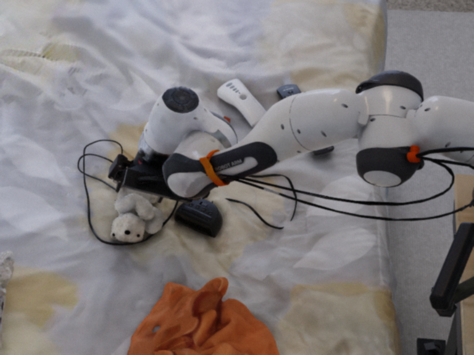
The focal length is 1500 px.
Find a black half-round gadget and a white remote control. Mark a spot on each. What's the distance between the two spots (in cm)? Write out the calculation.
Black half-round gadget: at (199, 212), depth: about 315.0 cm
White remote control: at (249, 103), depth: about 335.3 cm
Offset across the image: about 26.2 cm
Depth offset = 335.3 - 315.0 = 20.3 cm
Straight-line distance = sqrt(offset across the image^2 + depth offset^2) = sqrt(26.2^2 + 20.3^2) = 33.1 cm
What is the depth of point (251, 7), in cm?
360.5
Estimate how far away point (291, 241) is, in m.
3.156
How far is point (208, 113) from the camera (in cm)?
290.7
